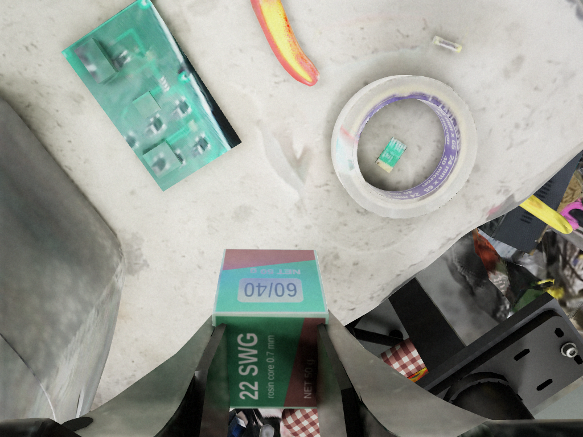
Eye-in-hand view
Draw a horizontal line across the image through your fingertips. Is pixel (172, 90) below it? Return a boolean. False.
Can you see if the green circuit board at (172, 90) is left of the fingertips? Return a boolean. true
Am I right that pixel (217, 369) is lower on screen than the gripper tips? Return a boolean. True.
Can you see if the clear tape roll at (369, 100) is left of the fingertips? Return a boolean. false
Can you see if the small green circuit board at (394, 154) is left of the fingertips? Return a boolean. false
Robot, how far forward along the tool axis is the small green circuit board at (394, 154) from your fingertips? Around 20.1 centimeters forward.
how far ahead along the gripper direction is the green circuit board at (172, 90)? Estimated 21.7 centimeters.
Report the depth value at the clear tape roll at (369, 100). The clear tape roll at (369, 100) sits about 32.2 centimeters away.
